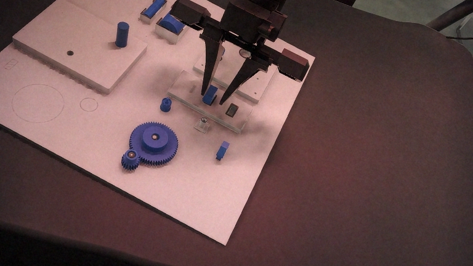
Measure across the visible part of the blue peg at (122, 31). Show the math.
Physical span ≈ 3.9 cm
Edge pixels: (121, 47), (123, 21)
Span in pixels = √((123 - 121)² + (47 - 21)²) = 26 px
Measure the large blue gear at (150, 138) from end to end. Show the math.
Physical span ≈ 6.3 cm
Edge pixels: (139, 125), (169, 161)
Span in pixels = √((169 - 139)² + (161 - 125)²) = 47 px
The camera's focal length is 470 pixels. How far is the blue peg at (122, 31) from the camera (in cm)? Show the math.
Distance = focal length · physical span / span in pixels = 470 · 3.9 / 26 = 70.5 cm
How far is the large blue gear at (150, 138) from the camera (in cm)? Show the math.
Distance = focal length · physical span / span in pixels = 470 · 6.3 / 47 = 63.0 cm
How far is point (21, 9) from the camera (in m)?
0.686
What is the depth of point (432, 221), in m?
0.677
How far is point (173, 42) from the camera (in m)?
0.721
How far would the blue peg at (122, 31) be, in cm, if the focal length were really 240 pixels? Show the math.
Distance = focal length · physical span / span in pixels = 240 · 3.9 / 26 = 36.0 cm
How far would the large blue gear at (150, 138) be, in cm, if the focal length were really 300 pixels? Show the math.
Distance = focal length · physical span / span in pixels = 300 · 6.3 / 47 = 40.2 cm
